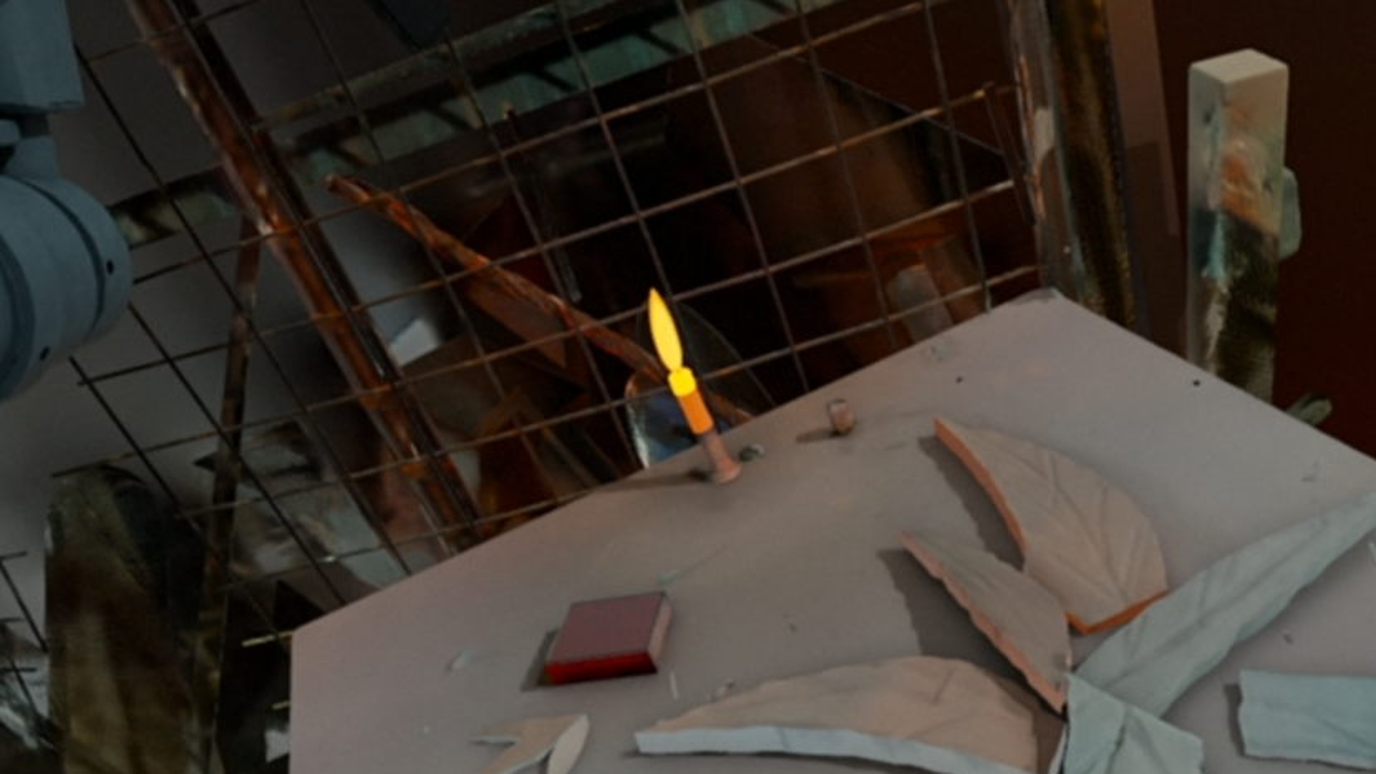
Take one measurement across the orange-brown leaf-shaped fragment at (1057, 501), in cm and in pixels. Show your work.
True span ≈ 4.6 cm
Opposite edges: (1011, 532), (1099, 474)
Apparent span = √((1099 − 1011)² + (532 − 474)²) = 105 px
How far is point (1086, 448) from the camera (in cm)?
54.5
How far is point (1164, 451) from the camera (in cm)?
52.5
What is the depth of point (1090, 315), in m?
0.65
